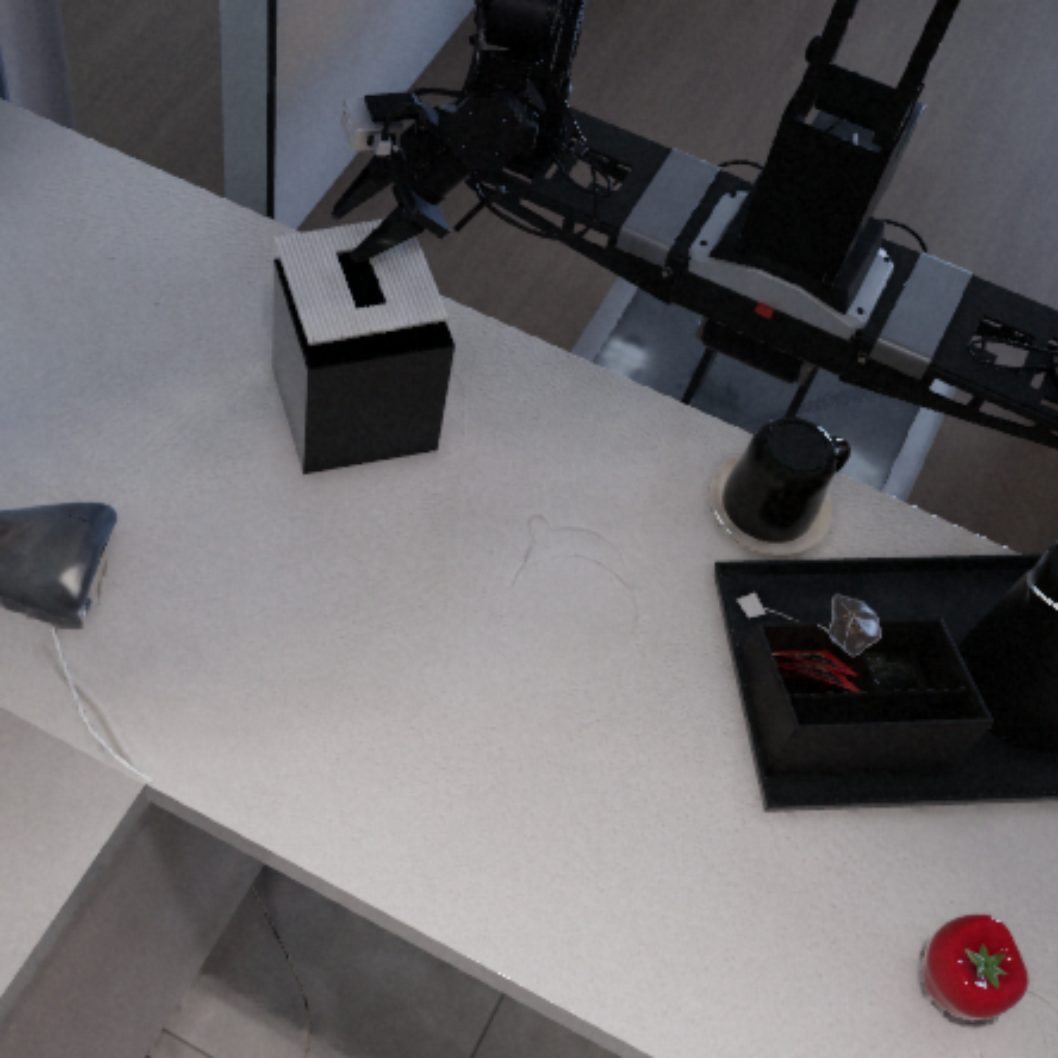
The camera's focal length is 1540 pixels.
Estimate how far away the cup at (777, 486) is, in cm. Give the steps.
Physical size ~ 11.5 cm
Edges: (751, 535), (812, 422)
Size in pixels = sqrt((812 - 751)**2 + (535 - 422)**2) = 128 px
Distance = focal length * physical size / size in pixels = 1540 * 11.5 / 128 = 138.4 cm
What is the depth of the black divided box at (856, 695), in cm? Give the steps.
Physical size ~ 18.1 cm
Edges: (748, 700), (976, 690)
Size in pixels = sqrt((976 - 748)**2 + (700 - 690)**2) = 228 px
Distance = focal length * physical size / size in pixels = 1540 * 18.1 / 228 = 122.3 cm
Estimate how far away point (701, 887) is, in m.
1.238
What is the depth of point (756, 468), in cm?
135.9
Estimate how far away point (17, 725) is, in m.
1.278
